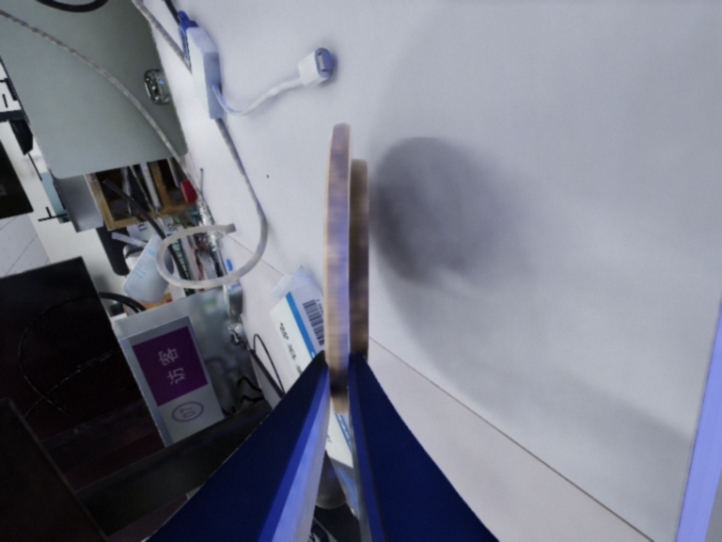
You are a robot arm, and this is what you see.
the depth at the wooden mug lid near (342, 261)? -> 10.1cm
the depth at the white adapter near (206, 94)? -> 32.8cm
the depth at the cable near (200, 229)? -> 43.0cm
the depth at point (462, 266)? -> 15.2cm
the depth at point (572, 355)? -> 12.2cm
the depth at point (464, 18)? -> 11.5cm
